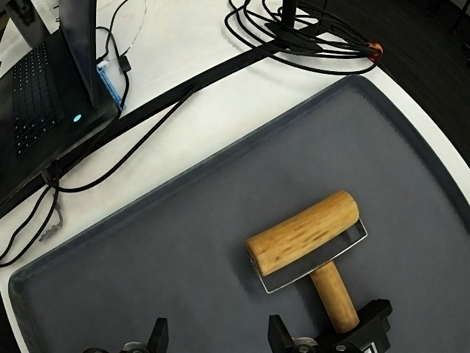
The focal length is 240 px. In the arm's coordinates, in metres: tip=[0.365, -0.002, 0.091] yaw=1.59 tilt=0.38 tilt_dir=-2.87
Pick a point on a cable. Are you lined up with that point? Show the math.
Cable: at (20, 254)
Going straight down, the gripper lands at: (224, 305)
Offset right in the picture ≈ -0.285 m
Offset up in the picture ≈ 0.027 m
Picture right, in the arm's axes = (cos(yaw), sin(yaw)) = (cos(1.59), sin(1.59)) = (-0.019, 1.000)
Picture up, in the arm's axes = (-sin(yaw), cos(yaw)) = (-1.000, -0.019)
Move = offset right · picture right + offset up · picture up = -0.285 · (-0.019, 1.000) + 0.027 · (-1.000, -0.019) = (-0.022, -0.286) m
Target = tip + move = (0.365, -0.002) + (-0.022, -0.286) = (0.343, -0.288) m
Distance to move = √((-0.022)² + (-0.286)²) = 0.287 m
Lined up (within 0.02 m)? 0.287 ≥ 0.02, so no
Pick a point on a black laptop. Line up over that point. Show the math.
Black laptop: at (19, 113)
Going straight down, the gripper lands at: (224, 305)
Offset right in the picture ≈ -0.360 m
Offset up in the picture ≈ 0.261 m
Picture right, in the arm's axes = (cos(yaw), sin(yaw)) = (cos(1.59), sin(1.59)) = (-0.019, 1.000)
Picture up, in the arm's axes = (-sin(yaw), cos(yaw)) = (-1.000, -0.019)
Move = offset right · picture right + offset up · picture up = -0.360 · (-0.019, 1.000) + 0.261 · (-1.000, -0.019) = (-0.254, -0.365) m
Target = tip + move = (0.365, -0.002) + (-0.254, -0.365) = (0.111, -0.367) m
Distance to move = √((-0.254)² + (-0.365)²) = 0.445 m
Already lined up (within 0.02 m)? 0.445 ≥ 0.02, so no
